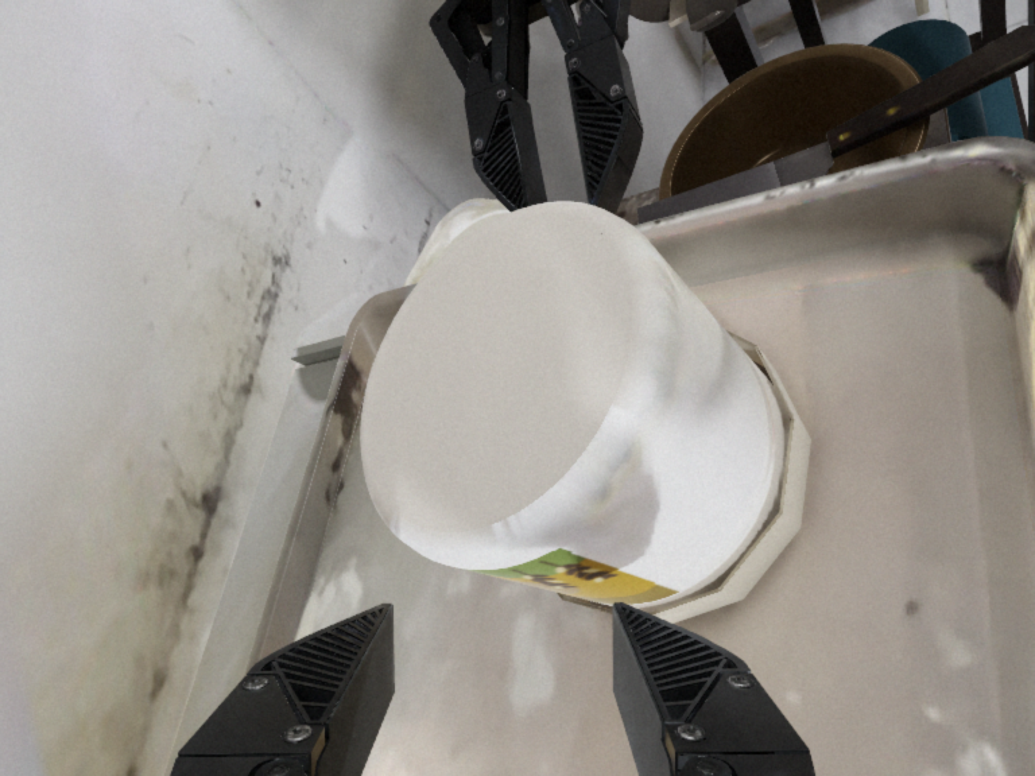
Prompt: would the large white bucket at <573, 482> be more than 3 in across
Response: yes

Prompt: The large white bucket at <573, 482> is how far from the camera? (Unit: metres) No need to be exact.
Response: 0.19 m

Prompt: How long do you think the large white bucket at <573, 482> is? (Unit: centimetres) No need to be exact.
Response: 19 cm

